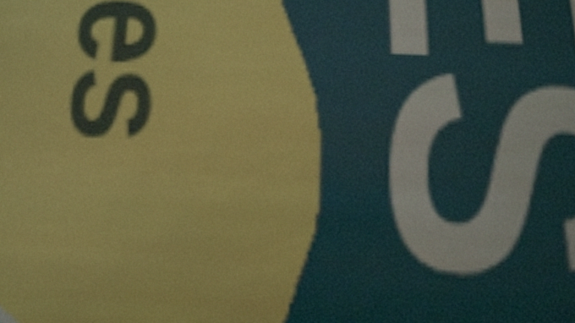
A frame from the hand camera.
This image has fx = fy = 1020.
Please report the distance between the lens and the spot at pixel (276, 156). I'd say 100 millimeters.
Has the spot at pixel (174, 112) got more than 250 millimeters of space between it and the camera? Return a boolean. False
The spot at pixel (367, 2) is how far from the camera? Estimated at 107 millimeters.
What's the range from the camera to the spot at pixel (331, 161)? Around 100 millimeters.
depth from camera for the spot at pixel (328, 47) That's 104 millimeters.
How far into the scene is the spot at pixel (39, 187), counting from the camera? Close to 99 millimeters.
